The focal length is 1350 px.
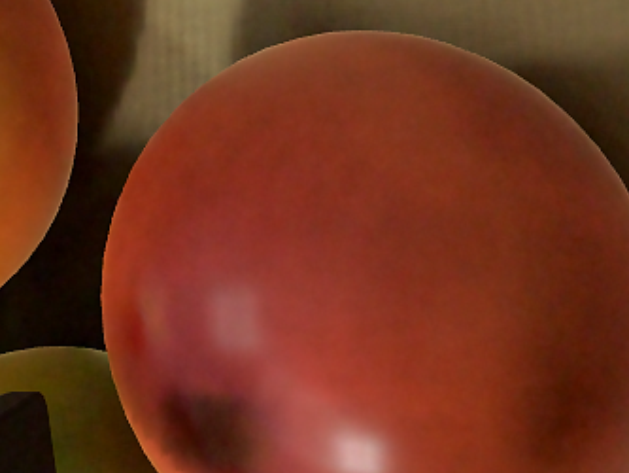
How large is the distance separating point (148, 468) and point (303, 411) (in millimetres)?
34

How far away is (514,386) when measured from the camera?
0.102m

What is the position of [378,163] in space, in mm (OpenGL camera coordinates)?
(5, 6, -104)

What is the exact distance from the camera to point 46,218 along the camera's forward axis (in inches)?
5.60

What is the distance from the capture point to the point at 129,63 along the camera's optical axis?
15.7 centimetres

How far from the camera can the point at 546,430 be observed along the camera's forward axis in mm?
104

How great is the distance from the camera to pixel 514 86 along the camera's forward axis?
4.51 inches

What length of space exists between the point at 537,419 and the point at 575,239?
0.047 ft

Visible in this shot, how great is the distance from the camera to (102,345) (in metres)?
0.165

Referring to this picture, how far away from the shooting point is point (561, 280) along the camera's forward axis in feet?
0.341

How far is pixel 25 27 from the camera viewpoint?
5.30 inches

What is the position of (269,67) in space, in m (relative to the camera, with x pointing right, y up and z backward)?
(-0.004, 0.014, -0.115)

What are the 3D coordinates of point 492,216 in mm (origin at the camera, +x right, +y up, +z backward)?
(14, 2, -103)

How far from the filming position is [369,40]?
0.117 metres

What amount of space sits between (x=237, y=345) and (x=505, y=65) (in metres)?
0.052
